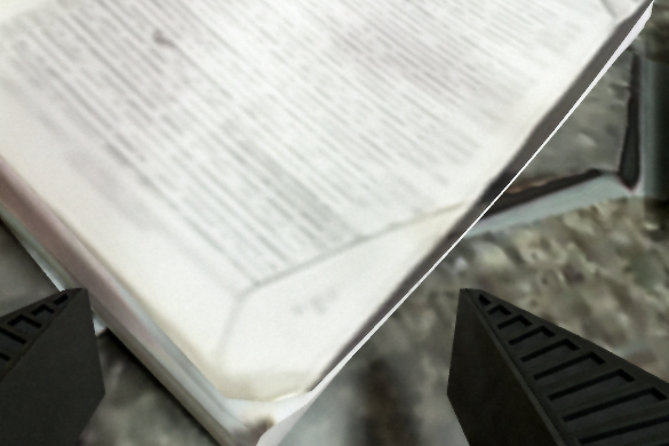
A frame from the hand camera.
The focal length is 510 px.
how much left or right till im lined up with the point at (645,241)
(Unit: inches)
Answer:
Right by 5.0 in.
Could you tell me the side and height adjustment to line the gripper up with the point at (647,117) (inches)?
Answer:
Right by 5.8 in and up by 1.3 in.
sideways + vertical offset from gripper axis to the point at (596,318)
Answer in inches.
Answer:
Right by 4.0 in and down by 0.8 in.
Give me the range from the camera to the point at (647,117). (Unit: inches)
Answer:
Approx. 8.3 in.
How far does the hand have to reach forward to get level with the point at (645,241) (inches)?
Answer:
Approx. 2.4 in.
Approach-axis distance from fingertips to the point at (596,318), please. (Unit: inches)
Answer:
Approx. 1.5 in.
